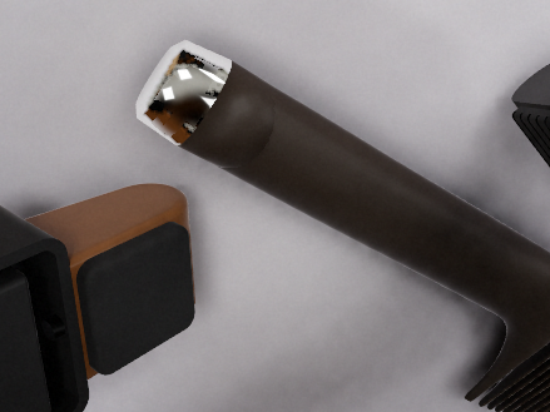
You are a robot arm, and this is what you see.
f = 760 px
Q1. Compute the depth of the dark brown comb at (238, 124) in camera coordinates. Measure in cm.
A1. roughly 13 cm

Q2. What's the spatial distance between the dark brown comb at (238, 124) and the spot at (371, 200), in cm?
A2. roughly 3 cm

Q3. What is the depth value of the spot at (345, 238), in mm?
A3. roughly 164 mm

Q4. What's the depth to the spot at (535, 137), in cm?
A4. roughly 12 cm

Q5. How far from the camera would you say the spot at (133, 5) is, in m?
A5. roughly 0.13 m

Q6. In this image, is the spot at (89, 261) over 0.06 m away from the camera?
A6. yes

